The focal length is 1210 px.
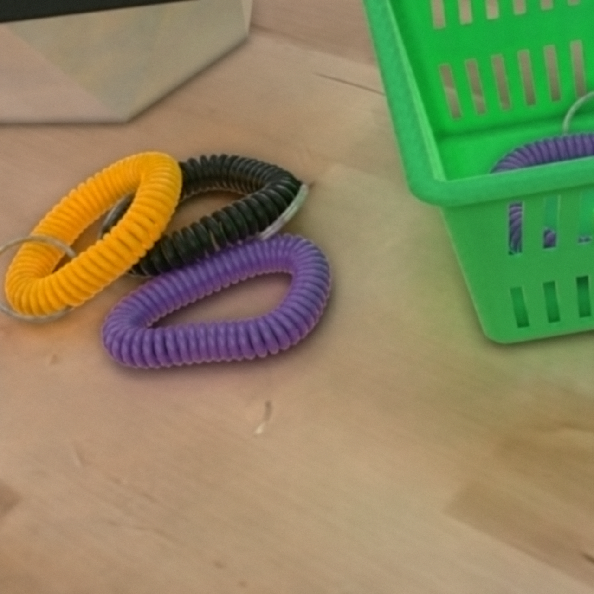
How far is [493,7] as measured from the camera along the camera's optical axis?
39.6 cm

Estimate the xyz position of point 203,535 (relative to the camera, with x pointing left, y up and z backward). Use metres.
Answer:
(0.020, -0.050, -0.255)

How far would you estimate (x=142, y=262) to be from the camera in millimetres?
305

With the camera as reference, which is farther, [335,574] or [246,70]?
[246,70]

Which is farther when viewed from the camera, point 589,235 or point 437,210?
point 437,210

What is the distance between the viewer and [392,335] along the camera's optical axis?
0.953ft

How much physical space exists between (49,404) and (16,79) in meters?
0.119

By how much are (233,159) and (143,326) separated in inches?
2.47

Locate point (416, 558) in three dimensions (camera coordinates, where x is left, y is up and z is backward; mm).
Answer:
(-24, -53, -242)

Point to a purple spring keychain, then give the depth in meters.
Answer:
[313, 282], 0.295 meters

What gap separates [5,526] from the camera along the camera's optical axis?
265mm

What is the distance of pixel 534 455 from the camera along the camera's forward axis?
0.257 meters

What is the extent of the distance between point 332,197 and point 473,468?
104mm

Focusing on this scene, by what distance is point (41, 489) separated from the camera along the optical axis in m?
0.271

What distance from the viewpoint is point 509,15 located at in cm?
32.6

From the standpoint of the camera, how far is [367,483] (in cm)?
25.8

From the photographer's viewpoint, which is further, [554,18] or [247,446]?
[554,18]

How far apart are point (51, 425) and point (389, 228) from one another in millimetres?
102

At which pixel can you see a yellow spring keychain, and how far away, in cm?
(31, 297), 30.4 cm
